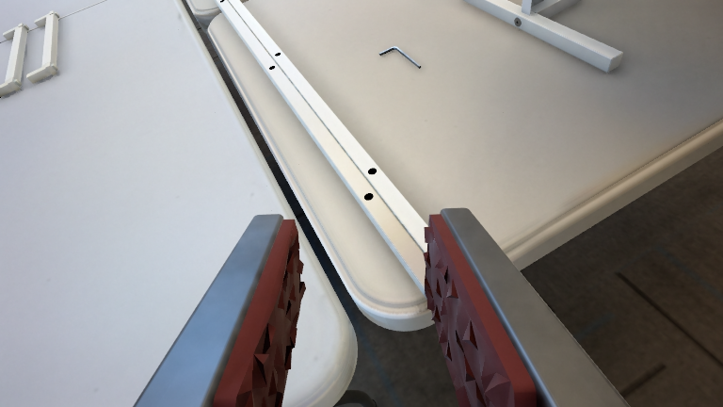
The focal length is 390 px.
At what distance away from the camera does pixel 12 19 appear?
0.818 meters

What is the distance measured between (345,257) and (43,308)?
0.891 ft

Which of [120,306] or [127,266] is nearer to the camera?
[120,306]

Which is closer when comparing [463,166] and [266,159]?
[463,166]

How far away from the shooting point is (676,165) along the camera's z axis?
1.054 feet

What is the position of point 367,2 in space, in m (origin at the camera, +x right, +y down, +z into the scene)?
(0.009, -0.289, 0.560)

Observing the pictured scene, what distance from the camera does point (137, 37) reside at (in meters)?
0.645

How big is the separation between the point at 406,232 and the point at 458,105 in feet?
0.545

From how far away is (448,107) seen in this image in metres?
0.392

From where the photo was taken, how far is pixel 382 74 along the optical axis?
0.447 m

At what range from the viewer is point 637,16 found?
420mm

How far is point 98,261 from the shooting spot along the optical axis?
362 millimetres

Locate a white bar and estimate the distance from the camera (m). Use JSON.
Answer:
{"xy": [280, 57], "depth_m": 0.484}

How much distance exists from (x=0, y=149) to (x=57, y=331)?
34.3 centimetres

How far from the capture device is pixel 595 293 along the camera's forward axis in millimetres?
970

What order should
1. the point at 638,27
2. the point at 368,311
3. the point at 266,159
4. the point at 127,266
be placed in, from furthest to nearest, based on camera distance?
the point at 266,159 > the point at 638,27 > the point at 127,266 > the point at 368,311

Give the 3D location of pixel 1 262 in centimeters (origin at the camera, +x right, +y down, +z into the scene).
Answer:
(-35.6, 5.8, 38.6)

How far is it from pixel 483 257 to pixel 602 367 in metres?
1.034
